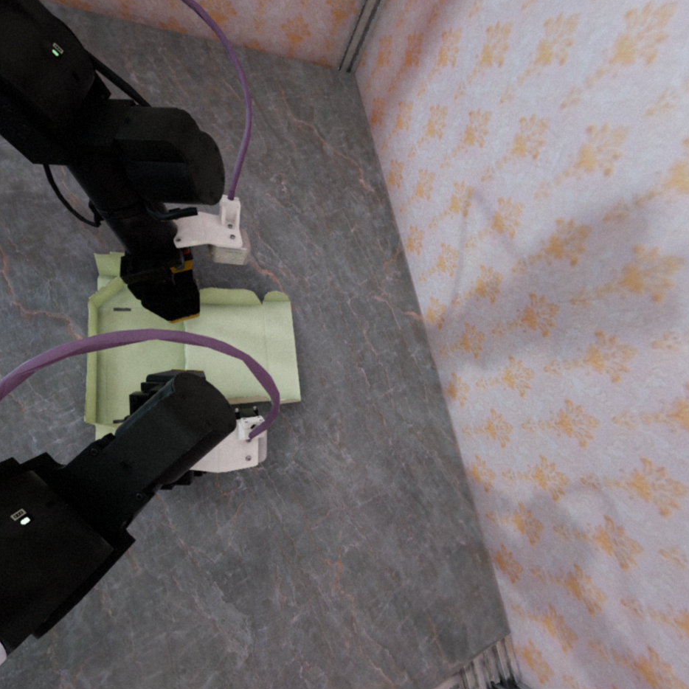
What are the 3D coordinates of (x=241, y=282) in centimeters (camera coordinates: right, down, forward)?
(-15.6, -9.3, 54.5)

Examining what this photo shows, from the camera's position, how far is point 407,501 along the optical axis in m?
0.554

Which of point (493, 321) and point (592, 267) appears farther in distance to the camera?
point (493, 321)

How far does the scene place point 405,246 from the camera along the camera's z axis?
68.7 centimetres

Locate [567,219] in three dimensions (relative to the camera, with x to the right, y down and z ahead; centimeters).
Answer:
(26.2, -14.6, 41.0)

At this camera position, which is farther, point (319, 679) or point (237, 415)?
point (319, 679)

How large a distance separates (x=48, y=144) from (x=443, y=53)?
553 mm

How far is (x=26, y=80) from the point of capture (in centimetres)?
23.2

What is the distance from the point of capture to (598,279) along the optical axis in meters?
0.388

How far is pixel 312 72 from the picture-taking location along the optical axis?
0.718 metres

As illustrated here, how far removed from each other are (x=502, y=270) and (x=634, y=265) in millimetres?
161

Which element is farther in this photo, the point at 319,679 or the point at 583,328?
the point at 319,679

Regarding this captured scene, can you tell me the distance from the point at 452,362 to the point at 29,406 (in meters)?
0.583

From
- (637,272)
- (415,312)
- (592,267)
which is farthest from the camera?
(415,312)

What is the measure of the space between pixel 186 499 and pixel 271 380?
0.285 metres

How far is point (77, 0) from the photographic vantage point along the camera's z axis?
580 mm

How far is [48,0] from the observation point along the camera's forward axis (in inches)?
22.55

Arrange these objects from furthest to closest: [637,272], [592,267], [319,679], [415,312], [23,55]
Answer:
1. [415,312]
2. [319,679]
3. [592,267]
4. [637,272]
5. [23,55]

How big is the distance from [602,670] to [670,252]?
0.516 metres

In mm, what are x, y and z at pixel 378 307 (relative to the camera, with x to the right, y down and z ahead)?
(60, -64, 630)

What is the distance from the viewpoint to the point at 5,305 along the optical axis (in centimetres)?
42.6

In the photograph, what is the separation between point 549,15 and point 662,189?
24.7 centimetres

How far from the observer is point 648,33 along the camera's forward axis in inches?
12.79
